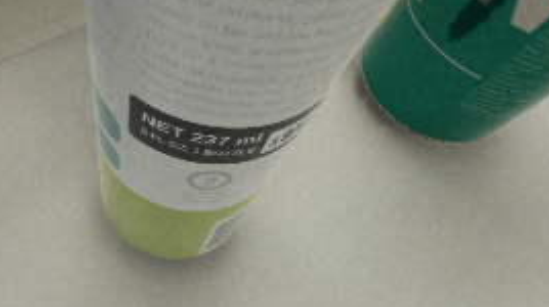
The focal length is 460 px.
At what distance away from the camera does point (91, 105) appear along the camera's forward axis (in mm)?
171

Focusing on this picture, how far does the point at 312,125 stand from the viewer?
198 mm

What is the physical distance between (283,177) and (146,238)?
2.59 inches

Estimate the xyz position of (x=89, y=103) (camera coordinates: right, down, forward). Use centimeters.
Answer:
(-7.4, -2.0, 17.1)

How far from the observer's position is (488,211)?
20.3cm

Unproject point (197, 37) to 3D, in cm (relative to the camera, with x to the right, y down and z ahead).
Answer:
(-1.0, -1.5, 5.7)

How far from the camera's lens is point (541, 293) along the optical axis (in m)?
0.19

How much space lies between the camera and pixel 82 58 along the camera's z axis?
17.9 centimetres

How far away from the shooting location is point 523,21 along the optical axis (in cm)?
14.7

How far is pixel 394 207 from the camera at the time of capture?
0.19m

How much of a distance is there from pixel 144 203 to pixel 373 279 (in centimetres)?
9.6

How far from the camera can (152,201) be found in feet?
0.35

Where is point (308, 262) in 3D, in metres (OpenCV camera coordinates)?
(0.009, 0.038, 0.170)

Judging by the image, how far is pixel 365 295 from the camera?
171 mm
